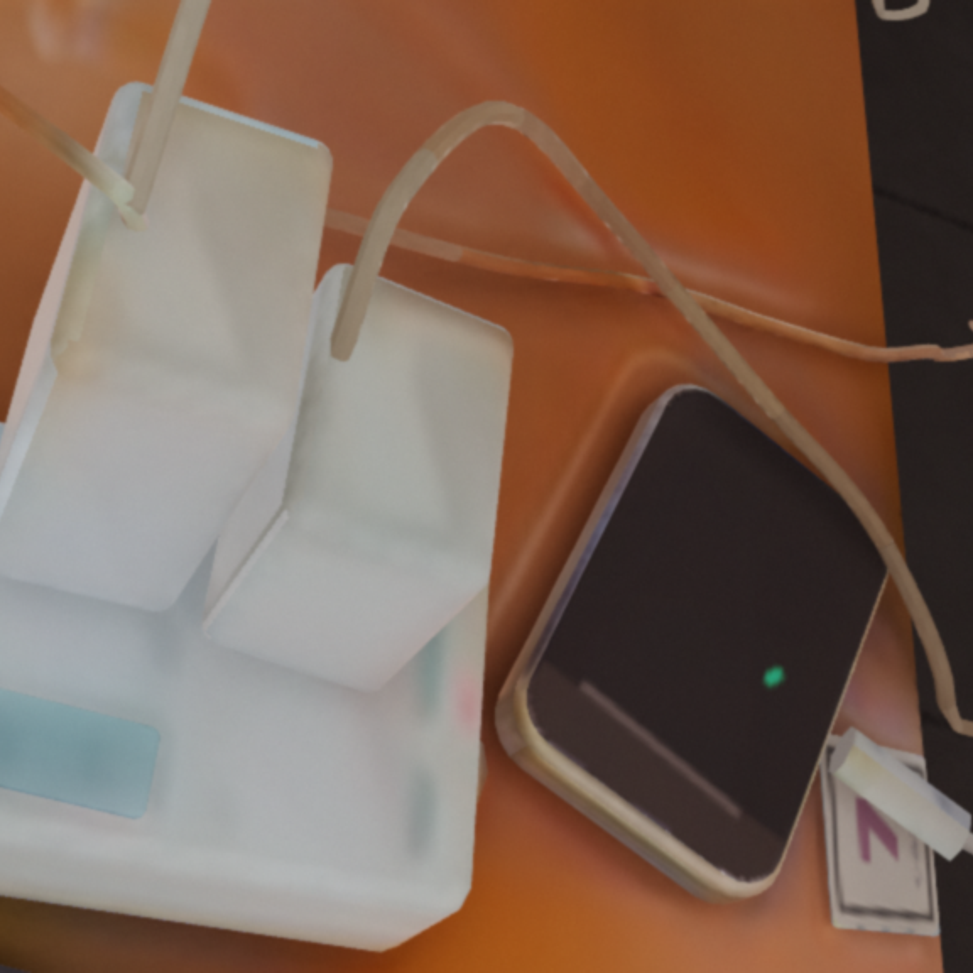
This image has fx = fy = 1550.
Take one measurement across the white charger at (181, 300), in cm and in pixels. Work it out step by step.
Real span ≈ 6.9 cm
Endpoints: (100, 599), (233, 113)
Span in the image = sqrt((233 - 100)^2 + (599 - 113)^2) = 504 px
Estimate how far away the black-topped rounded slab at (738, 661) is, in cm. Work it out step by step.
Real span ≈ 6.0 cm
Endpoints: (560, 571), (837, 712)
Span in the image = sqrt((837 - 560)^2 + (712 - 571)^2) = 311 px
Distance from the camera = focal length * real span / span in the image = 1550 * 6.0 / 311 = 29.9 cm
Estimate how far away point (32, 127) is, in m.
0.186
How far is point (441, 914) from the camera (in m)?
0.226
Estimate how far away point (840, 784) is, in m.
0.296
